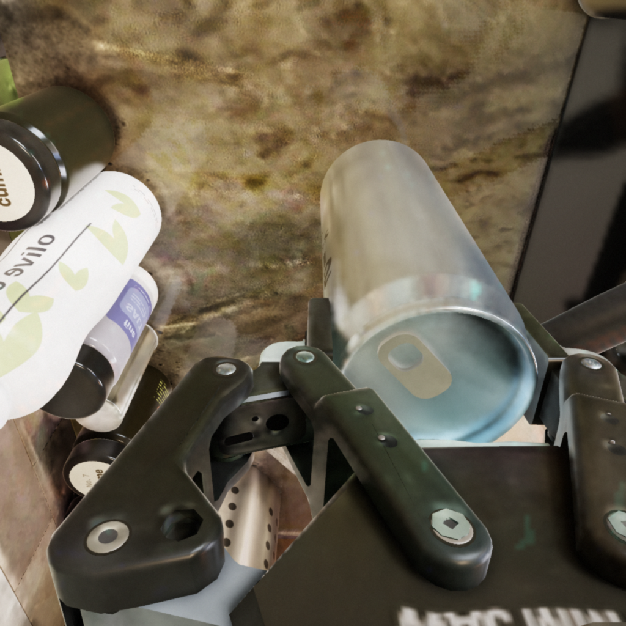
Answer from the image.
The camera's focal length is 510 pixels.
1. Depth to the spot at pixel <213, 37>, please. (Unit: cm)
I'd estimate 26.5 centimeters.
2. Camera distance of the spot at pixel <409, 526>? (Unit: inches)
Approximately 2.9 inches.
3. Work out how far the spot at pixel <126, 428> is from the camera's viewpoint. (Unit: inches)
Maybe 13.0 inches.
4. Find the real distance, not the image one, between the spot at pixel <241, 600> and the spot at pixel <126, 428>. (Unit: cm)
roughly 28.0 centimeters
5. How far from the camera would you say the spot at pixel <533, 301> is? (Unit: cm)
It's about 34.6 centimeters away.
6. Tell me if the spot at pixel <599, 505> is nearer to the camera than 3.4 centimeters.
no
